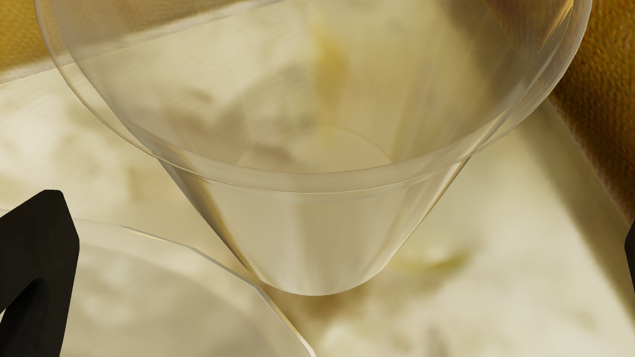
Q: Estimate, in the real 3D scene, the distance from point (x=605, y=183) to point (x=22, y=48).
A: Estimated: 212 millimetres.
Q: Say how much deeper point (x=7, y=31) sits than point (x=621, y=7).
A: 37 millimetres.
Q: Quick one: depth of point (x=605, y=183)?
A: That's 221 millimetres.
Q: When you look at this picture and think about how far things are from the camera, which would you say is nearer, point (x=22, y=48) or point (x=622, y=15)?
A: Point (x=622, y=15), by the look of it.
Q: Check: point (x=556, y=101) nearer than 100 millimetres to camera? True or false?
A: false
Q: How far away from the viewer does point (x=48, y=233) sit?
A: I'd say 102 millimetres.
